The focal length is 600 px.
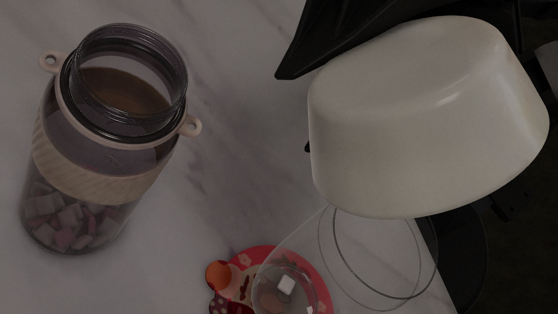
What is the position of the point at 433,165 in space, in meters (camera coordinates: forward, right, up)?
(0.249, 0.064, -0.004)

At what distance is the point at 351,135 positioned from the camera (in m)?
0.26

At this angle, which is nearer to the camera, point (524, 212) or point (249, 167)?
point (249, 167)

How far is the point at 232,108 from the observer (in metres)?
0.60

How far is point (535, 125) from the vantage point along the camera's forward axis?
0.867 feet

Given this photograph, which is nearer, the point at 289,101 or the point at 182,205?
the point at 182,205

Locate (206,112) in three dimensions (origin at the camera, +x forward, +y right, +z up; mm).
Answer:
(581, -71, 43)

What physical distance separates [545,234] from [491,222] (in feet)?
0.72

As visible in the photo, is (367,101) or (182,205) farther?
(182,205)

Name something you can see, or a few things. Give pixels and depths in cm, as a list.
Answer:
- small white bowl (453, 97): 24.3 cm
- bottle (105, 90): 40.4 cm

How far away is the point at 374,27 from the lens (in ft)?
1.01

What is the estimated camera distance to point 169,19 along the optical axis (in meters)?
0.61

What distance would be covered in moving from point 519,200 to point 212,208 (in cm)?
40.1

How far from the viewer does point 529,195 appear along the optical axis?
74.1cm

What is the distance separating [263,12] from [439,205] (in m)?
0.47

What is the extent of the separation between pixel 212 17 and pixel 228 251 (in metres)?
0.26

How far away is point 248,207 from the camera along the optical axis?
553 millimetres

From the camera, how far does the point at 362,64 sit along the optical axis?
29.1 centimetres
